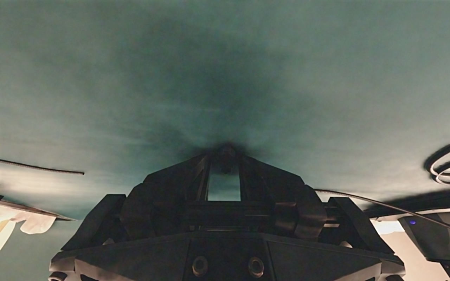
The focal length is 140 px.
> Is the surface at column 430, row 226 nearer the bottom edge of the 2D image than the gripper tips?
Yes.
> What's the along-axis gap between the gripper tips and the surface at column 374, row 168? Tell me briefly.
Roughly 0.013 m.
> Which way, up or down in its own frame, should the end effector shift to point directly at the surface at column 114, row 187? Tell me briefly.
Go down.
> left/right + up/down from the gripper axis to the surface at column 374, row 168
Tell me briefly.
Approximately 0.194 m to the right and 0.024 m down.
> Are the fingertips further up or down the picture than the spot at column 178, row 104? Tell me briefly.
The fingertips are further down in the picture.
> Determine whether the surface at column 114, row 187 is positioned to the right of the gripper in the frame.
No.
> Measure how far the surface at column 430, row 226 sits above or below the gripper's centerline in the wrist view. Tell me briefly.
Shift 0.173 m down to line up.
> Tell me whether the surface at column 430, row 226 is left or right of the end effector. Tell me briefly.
right
